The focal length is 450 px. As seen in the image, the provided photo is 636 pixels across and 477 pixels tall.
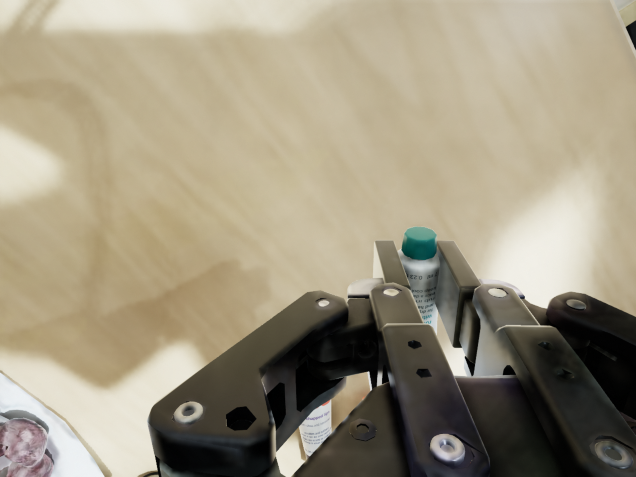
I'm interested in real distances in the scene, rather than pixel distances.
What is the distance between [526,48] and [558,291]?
13.0 centimetres

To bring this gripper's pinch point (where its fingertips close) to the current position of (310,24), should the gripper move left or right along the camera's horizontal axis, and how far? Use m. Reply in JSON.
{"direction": "left", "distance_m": 0.039}

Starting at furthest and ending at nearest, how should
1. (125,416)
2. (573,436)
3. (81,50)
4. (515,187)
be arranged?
(125,416), (515,187), (81,50), (573,436)

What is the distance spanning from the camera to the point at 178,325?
26.3 centimetres

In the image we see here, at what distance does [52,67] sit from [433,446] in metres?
0.23

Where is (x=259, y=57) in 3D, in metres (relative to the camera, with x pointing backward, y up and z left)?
(-0.205, 0.083, 0.027)

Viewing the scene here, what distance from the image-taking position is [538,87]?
0.681 feet

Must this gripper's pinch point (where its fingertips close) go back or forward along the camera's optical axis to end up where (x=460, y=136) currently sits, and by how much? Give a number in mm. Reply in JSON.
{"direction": "forward", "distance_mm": 48}

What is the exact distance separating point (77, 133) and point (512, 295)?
208 millimetres

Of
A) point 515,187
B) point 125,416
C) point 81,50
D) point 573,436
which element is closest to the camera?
point 573,436

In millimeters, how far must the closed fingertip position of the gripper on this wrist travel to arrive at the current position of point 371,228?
69

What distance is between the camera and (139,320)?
262mm

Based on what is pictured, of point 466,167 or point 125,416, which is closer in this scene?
point 466,167

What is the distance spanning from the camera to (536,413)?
0.08 m

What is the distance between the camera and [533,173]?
22.3 cm

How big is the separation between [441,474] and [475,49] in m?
0.19

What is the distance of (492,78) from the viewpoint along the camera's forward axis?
206 mm

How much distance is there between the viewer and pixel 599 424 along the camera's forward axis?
0.243 ft

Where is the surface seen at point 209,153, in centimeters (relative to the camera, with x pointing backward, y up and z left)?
(-22.3, 4.2, 5.4)

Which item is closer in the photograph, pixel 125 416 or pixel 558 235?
pixel 558 235

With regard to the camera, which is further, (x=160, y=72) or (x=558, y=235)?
(x=558, y=235)

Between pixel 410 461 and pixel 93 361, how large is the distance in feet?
0.84

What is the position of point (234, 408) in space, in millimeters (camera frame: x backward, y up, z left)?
(-84, -32, 16)

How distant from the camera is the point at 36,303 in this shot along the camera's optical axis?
25.9 cm

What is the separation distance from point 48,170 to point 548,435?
0.24 metres

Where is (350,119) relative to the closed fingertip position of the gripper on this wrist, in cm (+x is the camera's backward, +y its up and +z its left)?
(-4.5, 6.7, 2.0)

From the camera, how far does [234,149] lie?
0.22m
